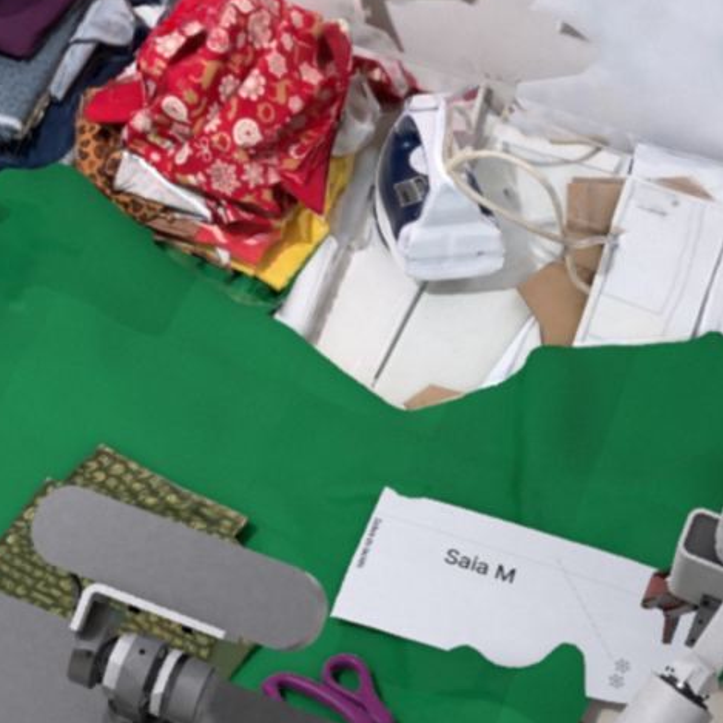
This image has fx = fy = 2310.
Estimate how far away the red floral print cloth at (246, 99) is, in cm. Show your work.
True span: about 23.2 cm
Edge pixels: (176, 188), (317, 12)
Apparent span = sqrt((317 - 176)^2 + (188 - 12)^2) = 226 px
Depth = focal length * true span / apparent span = 2310 * 23.2 / 226 = 237.1 cm
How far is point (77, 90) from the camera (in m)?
2.40
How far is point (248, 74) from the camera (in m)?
2.28
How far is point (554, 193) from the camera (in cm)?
221.9
